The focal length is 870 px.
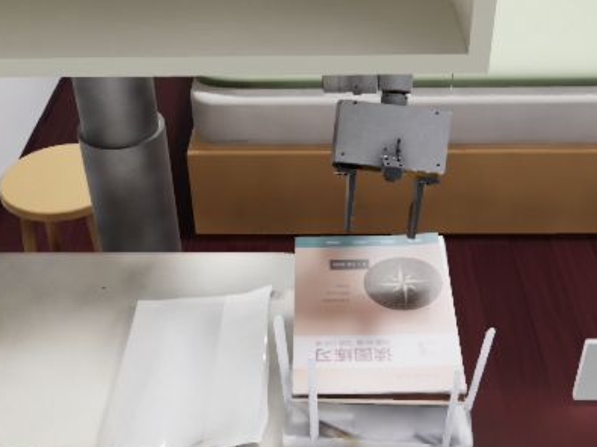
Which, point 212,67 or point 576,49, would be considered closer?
point 212,67

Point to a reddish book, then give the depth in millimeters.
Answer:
(328, 397), 1055 millimeters

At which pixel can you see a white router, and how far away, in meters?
[342,434], 1.067 meters

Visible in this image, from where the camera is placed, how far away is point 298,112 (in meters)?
2.426

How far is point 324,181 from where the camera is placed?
2548mm

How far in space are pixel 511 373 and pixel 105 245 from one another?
1.107 meters

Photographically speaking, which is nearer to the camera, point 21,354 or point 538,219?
point 21,354

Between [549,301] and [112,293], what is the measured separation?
1.448 metres

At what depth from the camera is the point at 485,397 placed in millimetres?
2132

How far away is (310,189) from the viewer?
2.565 meters

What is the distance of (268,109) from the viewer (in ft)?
7.950

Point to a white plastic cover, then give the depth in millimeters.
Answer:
(174,358), 1212 millimeters

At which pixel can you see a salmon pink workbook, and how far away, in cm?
(377,287), 119.0 cm

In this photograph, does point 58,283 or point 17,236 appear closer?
point 58,283

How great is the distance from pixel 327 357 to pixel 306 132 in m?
1.438

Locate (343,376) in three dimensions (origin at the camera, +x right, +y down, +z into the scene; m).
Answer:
(0.056, 0.188, 1.065)

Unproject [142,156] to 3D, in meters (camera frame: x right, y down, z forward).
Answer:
(-0.274, -0.118, 1.525)

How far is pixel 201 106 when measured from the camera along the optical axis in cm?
243.2

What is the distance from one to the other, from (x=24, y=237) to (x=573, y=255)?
1545 millimetres

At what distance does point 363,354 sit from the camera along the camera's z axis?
109.4 centimetres

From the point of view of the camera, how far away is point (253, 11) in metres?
0.787
